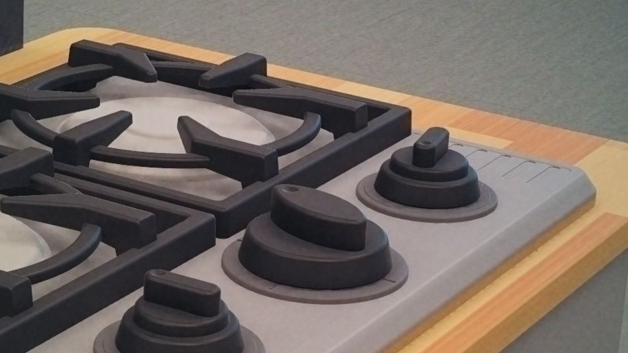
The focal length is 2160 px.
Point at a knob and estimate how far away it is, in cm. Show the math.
Location: (295, 231)
Edges: (251, 221), (392, 268)
Size in the image = sqrt((392 - 251)**2 + (268 - 221)**2) = 149 px
Actual size ~ 4.7 cm
Distance = focal length * actual size / size in the image = 2160 * 4.7 / 149 = 68.1 cm
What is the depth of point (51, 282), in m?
0.65
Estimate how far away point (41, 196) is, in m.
0.67
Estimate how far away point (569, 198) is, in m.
0.76
